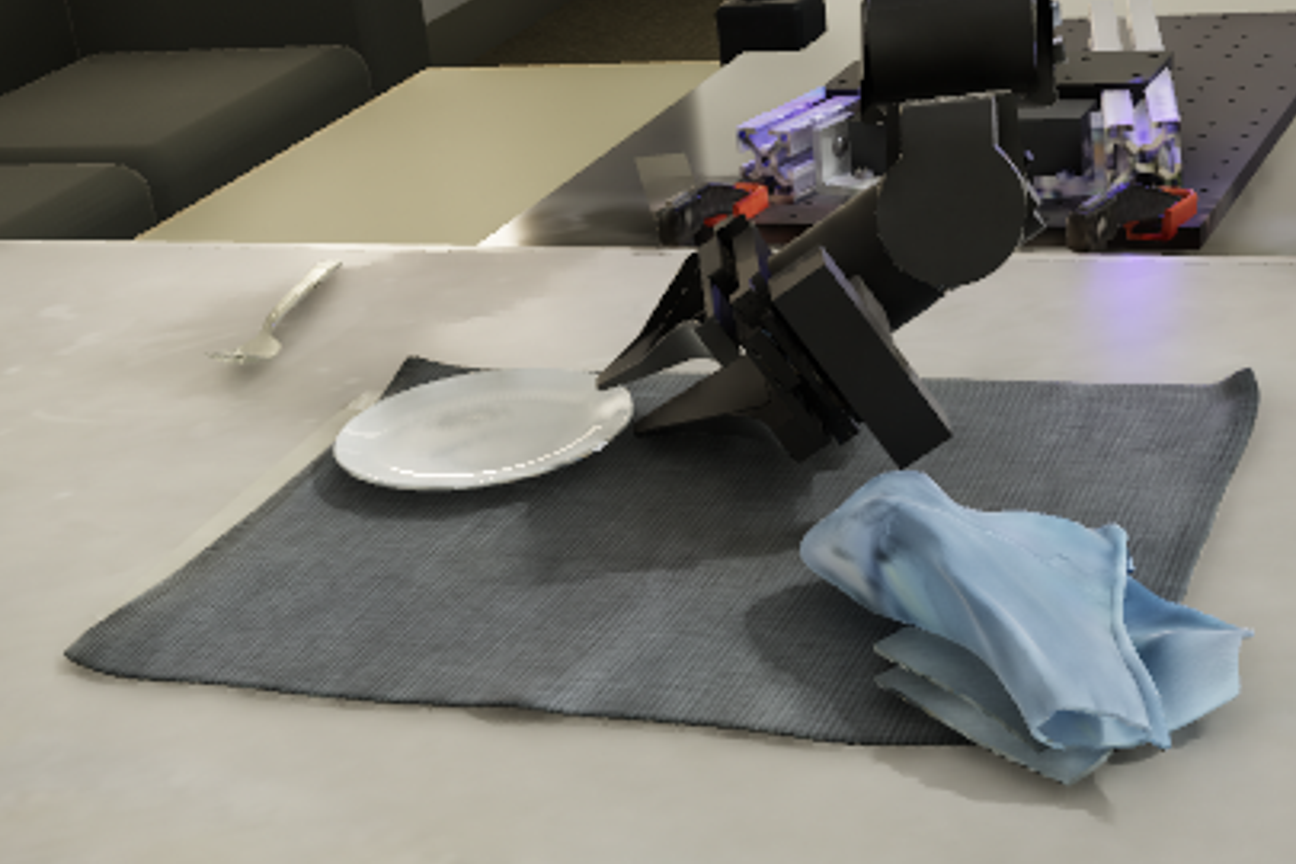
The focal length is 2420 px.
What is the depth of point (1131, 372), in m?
1.110
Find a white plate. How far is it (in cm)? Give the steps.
Pixel: (568, 404)
Opposite edges: (336, 458), (629, 399)
Apparent size = sqrt((629 - 336)**2 + (458 - 399)**2) = 299 px
Physical size ~ 13.9 cm
Distance from the camera = focal length * physical size / apparent size = 2420 * 13.9 / 299 = 112.5 cm
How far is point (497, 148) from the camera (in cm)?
280.9
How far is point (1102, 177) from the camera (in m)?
1.375
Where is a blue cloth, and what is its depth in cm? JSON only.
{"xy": [1041, 638], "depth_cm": 81.6}
